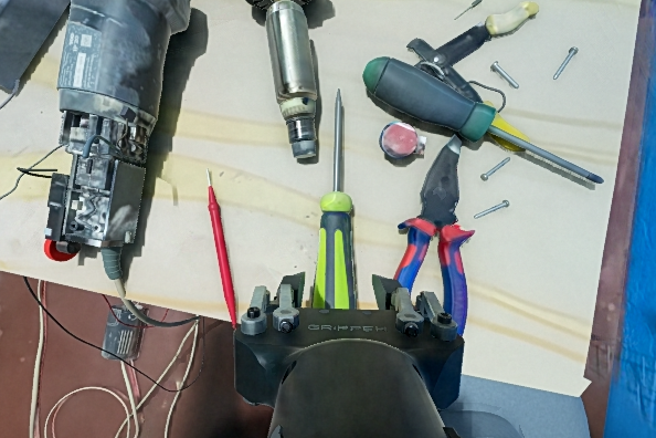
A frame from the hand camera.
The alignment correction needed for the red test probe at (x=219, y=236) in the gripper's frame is 103 mm to the left and 28 mm up.
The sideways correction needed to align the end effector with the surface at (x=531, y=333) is 171 mm to the right.
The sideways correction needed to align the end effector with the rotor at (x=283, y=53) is 44 mm to the left.
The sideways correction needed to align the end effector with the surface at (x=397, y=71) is 47 mm to the right.
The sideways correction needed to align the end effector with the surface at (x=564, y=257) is 202 mm to the right.
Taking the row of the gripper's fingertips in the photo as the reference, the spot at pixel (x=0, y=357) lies below it.
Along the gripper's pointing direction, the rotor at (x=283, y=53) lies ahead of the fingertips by 24 mm.
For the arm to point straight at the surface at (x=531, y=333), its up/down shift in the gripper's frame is 57 mm down.
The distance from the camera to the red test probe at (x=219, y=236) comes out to 254 mm.
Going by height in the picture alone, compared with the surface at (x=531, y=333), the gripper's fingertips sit higher.
